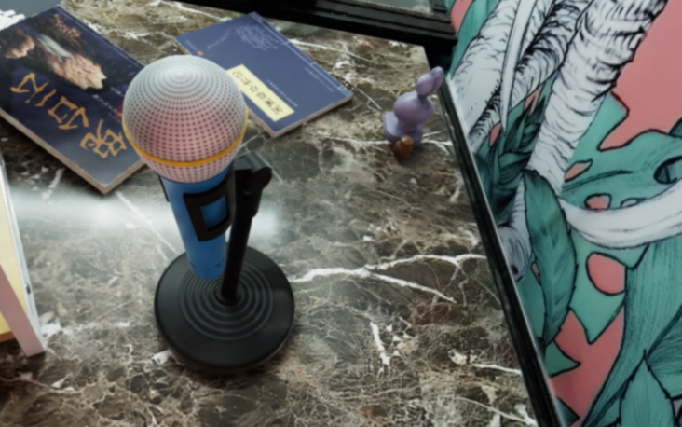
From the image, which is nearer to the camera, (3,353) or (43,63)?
(3,353)

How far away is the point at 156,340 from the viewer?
1.289 feet

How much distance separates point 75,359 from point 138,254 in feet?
0.33

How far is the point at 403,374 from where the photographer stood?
43.8 centimetres

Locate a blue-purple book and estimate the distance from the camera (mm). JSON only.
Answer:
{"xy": [271, 69], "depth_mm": 617}

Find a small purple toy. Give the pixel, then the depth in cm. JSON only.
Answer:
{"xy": [405, 114], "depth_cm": 58.1}

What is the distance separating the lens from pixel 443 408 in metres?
0.43

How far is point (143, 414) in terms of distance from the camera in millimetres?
359

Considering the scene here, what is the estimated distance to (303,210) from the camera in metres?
0.51

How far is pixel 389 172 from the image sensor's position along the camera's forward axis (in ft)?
1.90

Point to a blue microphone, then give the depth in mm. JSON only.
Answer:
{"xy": [176, 106], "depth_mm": 194}

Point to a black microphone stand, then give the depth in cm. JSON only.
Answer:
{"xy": [262, 308], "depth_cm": 41.4}

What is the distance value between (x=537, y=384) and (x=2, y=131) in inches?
22.61

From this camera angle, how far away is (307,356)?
422mm

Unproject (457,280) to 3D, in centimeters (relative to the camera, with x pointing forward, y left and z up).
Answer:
(51.7, -11.3, -6.5)

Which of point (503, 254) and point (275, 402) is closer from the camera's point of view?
point (275, 402)

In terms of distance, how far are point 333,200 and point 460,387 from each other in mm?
210

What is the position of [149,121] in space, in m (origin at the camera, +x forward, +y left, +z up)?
(0.195, 0.074, 0.035)

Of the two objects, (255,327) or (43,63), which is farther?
(43,63)

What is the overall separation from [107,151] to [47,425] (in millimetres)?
241

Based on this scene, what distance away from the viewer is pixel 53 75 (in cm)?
49.6
